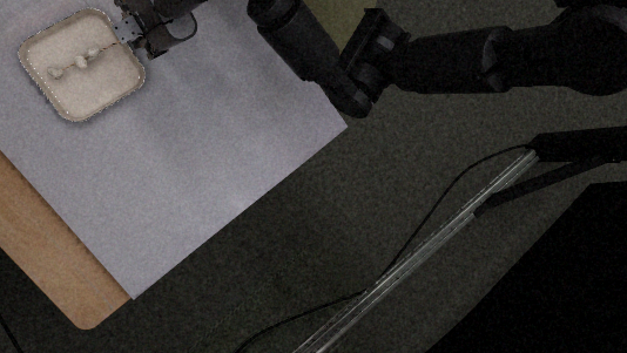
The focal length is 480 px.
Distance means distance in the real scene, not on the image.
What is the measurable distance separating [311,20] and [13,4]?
51.8cm

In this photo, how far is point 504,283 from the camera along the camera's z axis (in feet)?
5.202

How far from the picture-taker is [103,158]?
807 mm

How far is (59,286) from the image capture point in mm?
811

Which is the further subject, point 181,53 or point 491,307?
point 491,307

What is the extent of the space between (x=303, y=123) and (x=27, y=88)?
0.461 m

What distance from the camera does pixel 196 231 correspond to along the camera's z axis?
2.807 feet

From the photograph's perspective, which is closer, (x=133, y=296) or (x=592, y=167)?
(x=133, y=296)

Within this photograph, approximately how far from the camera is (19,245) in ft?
2.598

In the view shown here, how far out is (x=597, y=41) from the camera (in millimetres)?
424

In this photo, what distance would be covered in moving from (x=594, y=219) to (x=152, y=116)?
1.402 meters

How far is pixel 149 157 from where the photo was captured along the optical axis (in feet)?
2.720

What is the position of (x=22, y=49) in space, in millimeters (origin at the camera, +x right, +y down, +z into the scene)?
(-456, -199, 757)

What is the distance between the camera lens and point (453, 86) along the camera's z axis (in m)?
0.552

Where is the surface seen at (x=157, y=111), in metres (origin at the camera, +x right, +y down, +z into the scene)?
(-0.269, -0.112, 0.832)

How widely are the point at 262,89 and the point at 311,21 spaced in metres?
0.332

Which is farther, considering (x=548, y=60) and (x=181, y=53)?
(x=181, y=53)
